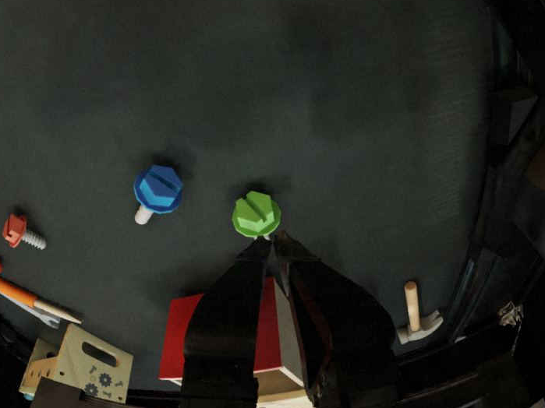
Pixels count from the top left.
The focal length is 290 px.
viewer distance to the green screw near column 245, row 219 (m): 0.19
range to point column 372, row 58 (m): 0.15
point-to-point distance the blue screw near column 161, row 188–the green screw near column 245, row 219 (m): 0.06
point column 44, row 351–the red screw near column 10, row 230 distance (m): 0.41
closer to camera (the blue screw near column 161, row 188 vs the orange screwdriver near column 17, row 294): blue screw
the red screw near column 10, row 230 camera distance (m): 0.18
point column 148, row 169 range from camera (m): 0.18
